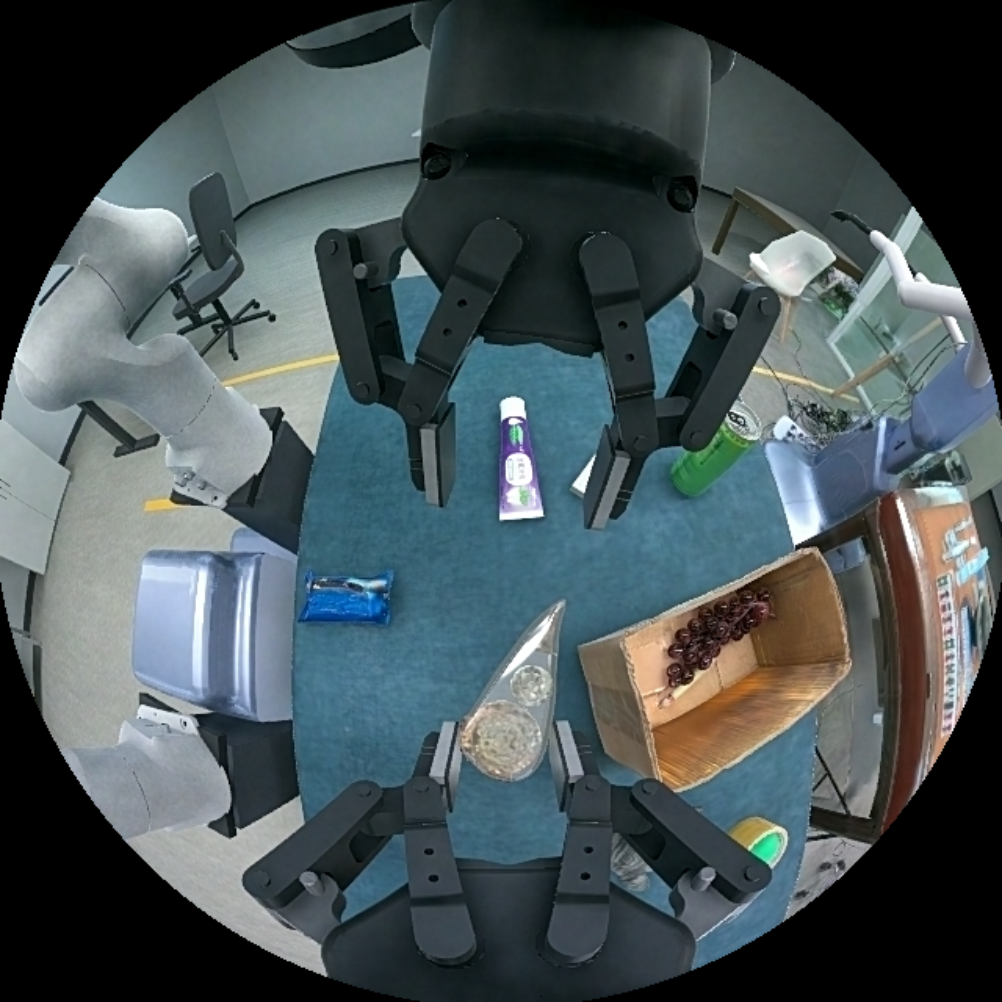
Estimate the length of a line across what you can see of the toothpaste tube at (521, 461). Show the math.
Physical size ≈ 13.1 cm
Edges: (521, 416), (521, 518)
Apparent size = 518 − 416 = 102 px
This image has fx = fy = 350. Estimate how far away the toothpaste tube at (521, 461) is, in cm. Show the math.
Depth = focal length × physical size ÷ apparent size = 350 × 13.1 ÷ 102 = 45.0 cm
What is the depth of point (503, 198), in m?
0.064
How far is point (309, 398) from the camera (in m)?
1.447
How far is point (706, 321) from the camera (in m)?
0.081
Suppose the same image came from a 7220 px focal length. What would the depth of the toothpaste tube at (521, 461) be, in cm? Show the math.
Depth = focal length × physical size ÷ apparent size = 7220 × 13.1 ÷ 102 = 927.3 cm
